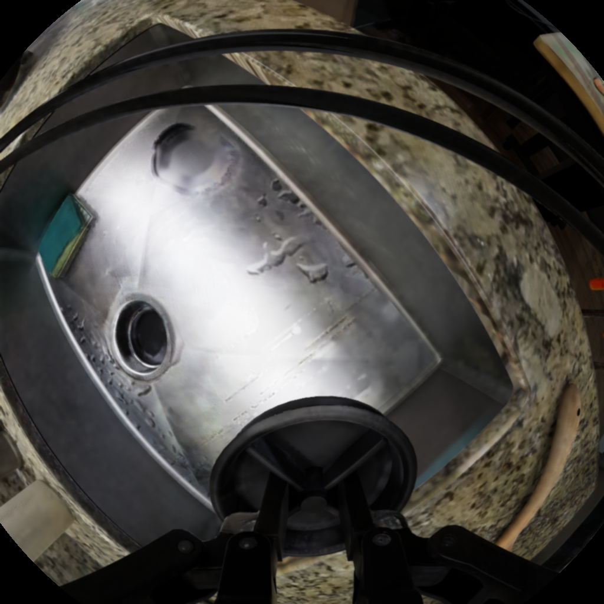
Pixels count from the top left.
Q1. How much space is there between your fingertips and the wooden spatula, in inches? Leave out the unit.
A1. 8.1

